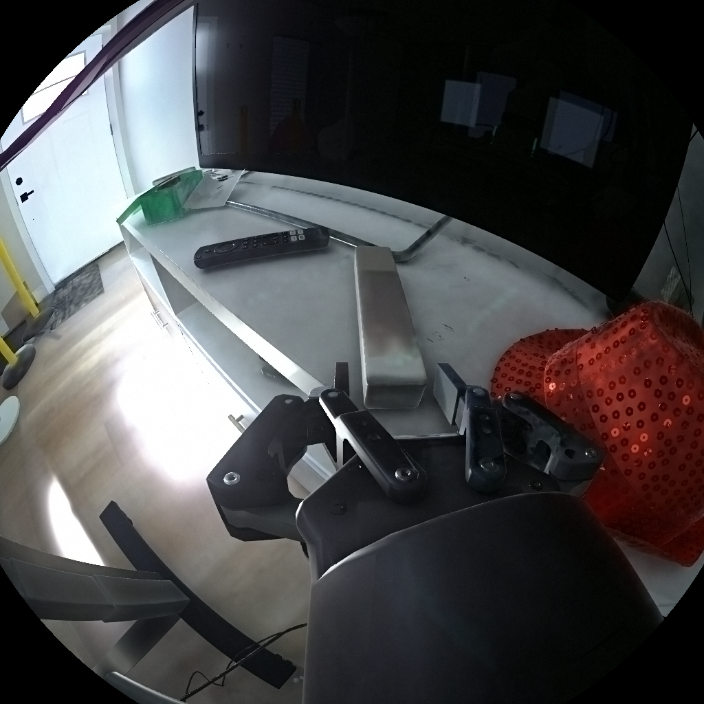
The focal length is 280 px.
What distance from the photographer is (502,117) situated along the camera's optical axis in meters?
0.191

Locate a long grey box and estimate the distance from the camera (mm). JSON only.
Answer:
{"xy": [394, 364], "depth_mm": 157}

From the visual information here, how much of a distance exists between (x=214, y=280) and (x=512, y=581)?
12.07 inches

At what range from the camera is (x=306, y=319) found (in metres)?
0.221

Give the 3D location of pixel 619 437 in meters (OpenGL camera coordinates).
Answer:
(0.138, -0.044, -0.095)

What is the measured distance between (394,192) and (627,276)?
0.302m

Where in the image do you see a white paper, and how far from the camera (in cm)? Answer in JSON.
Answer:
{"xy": [205, 190], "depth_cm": 46.5}

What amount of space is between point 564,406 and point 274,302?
0.756 feet

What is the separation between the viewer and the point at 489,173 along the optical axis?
24.0 cm

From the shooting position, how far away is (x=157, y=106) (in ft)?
2.879

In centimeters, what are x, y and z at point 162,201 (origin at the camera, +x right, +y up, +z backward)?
(-33.9, 26.9, -37.8)

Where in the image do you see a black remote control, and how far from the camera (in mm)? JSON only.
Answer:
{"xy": [317, 241], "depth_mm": 285}

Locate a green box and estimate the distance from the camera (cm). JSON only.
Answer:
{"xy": [164, 205], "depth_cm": 38.4}

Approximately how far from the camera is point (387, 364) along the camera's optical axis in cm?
15.7

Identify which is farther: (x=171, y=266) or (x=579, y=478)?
(x=171, y=266)

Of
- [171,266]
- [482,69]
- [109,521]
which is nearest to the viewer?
[482,69]

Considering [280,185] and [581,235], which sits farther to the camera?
[280,185]

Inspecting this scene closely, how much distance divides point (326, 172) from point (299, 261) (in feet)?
0.678

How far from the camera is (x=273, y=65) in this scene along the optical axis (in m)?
0.290

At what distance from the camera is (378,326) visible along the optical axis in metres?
0.178

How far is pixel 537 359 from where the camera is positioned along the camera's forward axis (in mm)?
173
